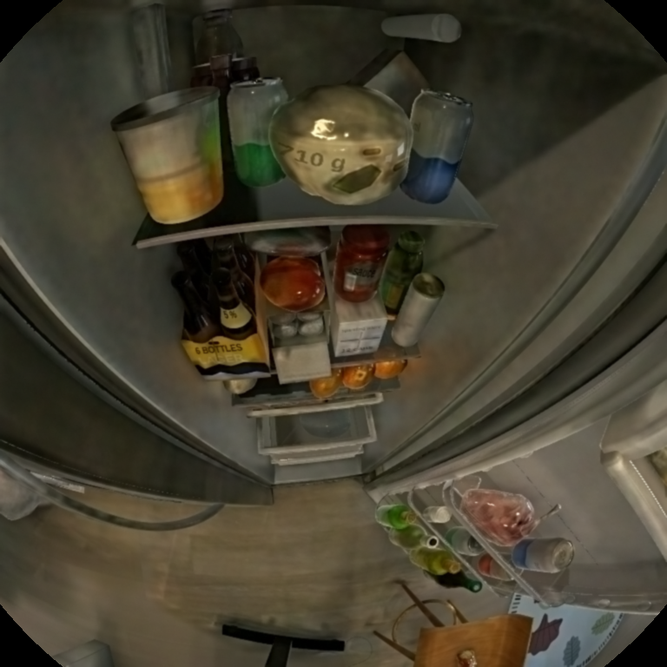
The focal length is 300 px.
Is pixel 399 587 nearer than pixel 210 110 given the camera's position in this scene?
No

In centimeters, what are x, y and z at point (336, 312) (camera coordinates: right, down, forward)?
(0.5, -3.5, 48.3)

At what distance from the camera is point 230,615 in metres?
0.948

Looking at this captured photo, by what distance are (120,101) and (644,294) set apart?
1.638 ft

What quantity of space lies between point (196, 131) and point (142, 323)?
215mm

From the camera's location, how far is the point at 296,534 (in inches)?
49.13

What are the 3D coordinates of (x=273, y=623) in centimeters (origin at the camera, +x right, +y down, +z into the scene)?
(-30.2, 144.9, 95.2)

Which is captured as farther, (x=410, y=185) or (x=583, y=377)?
(x=410, y=185)

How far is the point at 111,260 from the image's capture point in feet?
0.741

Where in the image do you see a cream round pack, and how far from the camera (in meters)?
(356, 141), 0.205 meters

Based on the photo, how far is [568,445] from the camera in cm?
28.8

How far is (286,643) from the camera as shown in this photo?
797 mm

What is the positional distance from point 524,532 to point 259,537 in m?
1.325

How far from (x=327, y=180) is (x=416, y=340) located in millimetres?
397

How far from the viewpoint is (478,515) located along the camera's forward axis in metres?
0.392

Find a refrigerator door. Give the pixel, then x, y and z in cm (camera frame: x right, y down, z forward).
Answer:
[100, 421], at (-24.0, 9.1, 22.9)

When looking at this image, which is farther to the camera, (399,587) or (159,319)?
(399,587)

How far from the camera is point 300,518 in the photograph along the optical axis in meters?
1.296

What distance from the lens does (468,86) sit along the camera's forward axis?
0.906 feet
